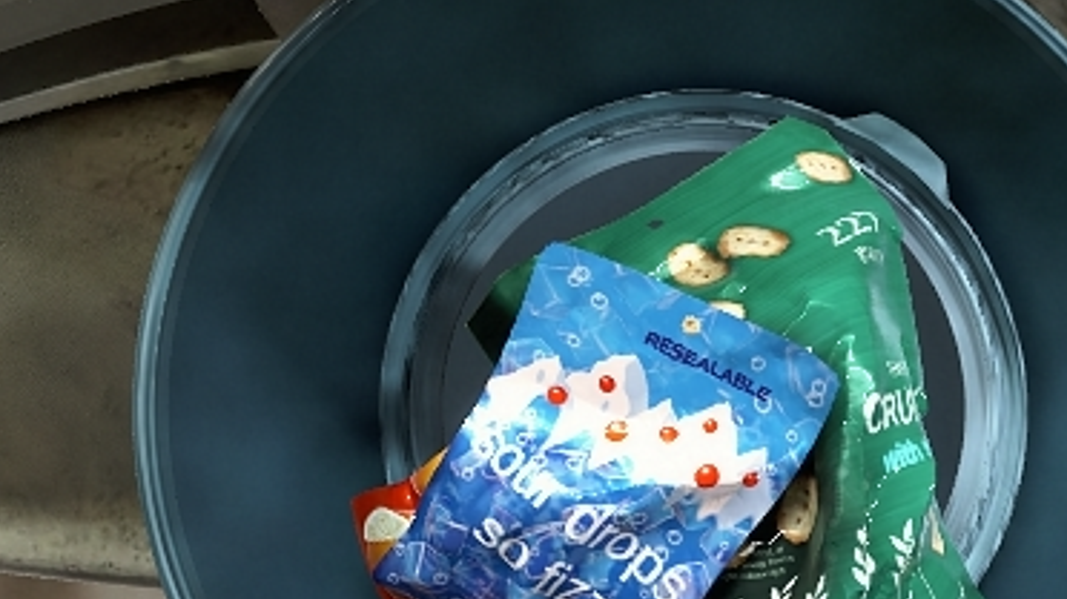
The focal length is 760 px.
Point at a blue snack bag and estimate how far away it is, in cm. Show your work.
Position in the image: (592, 500)
Endpoints: (467, 419), (730, 558)
Size in pixels = sqrt((730 - 467)^2 + (558 - 419)^2) = 297 px
Real size ≈ 7.7 cm
Distance from the camera = focal length * real size / size in pixels = 760 * 7.7 / 297 = 19.7 cm
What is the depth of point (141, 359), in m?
0.167
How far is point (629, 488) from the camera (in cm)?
18.5
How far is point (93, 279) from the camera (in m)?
0.303
